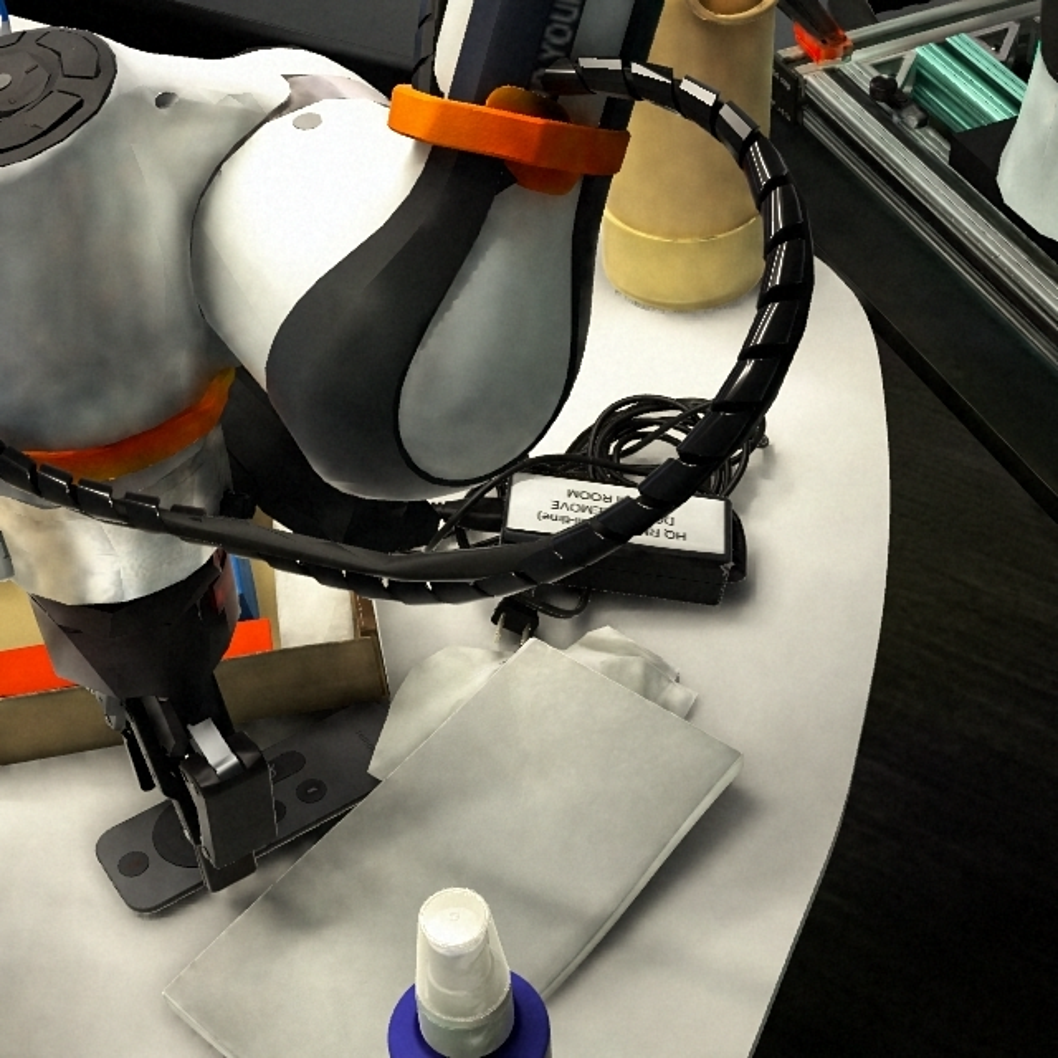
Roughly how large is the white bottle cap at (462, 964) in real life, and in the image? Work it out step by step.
Physical size ~ 4.0 cm
Opposite edges: (462, 888), (462, 1021)
Apparent size = 1021 - 888 = 133 px
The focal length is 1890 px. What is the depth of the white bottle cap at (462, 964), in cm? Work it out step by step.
Distance = focal length * physical size / apparent size = 1890 * 4.0 / 133 = 56.8 cm
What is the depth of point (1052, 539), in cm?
202.1
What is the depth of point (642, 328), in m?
1.057
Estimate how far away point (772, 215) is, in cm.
48.3
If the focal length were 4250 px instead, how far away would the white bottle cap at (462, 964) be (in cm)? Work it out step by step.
Distance = focal length * physical size / apparent size = 4250 * 4.0 / 133 = 127.8 cm
